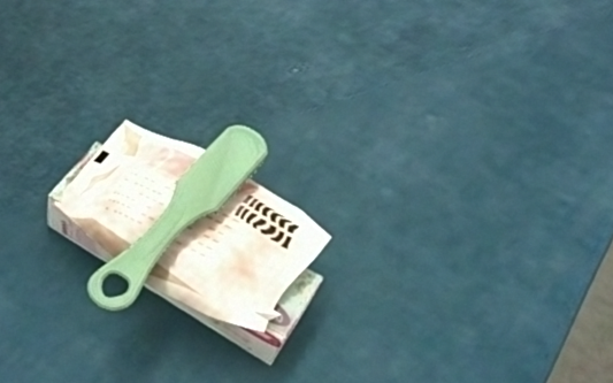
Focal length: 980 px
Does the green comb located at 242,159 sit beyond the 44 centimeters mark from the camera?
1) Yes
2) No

1

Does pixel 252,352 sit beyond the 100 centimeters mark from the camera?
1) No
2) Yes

1

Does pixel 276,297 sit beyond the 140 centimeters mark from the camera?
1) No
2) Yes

1

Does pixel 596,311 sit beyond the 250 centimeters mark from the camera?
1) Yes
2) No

2

